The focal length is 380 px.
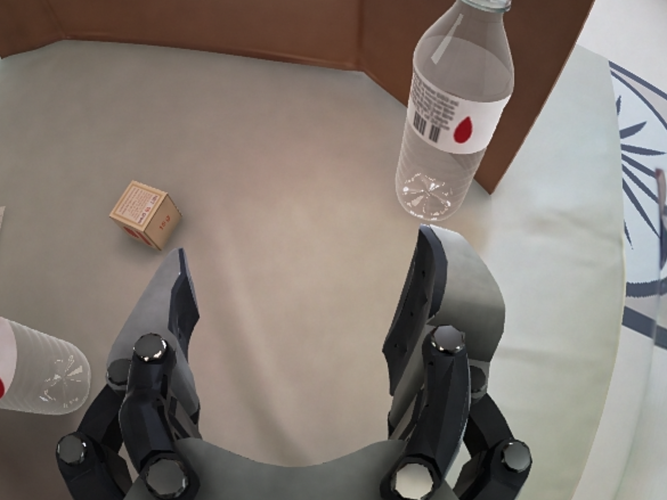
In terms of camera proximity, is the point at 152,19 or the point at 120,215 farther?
the point at 152,19

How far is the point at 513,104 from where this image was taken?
0.868 feet

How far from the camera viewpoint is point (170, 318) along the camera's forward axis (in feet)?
0.312

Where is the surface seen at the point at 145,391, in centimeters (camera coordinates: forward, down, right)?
(6.7, 2.9, -3.7)

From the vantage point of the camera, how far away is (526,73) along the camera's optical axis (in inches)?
9.24

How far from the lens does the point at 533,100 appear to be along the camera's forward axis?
246mm

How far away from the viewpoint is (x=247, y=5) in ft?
1.211

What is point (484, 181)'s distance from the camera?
356mm

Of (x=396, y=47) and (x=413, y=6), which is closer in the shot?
(x=413, y=6)

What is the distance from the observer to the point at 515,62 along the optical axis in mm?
236

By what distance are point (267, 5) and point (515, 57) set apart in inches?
11.16

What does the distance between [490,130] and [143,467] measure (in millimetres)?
255

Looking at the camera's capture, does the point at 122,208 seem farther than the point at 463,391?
Yes

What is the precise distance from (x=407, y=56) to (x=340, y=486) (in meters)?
0.377

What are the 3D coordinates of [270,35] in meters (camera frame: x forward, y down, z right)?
(0.406, -0.260, -0.073)

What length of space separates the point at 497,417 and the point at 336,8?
0.401 m

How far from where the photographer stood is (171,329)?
0.305 ft

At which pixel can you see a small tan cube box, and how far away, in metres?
(152, 227), 0.306 metres
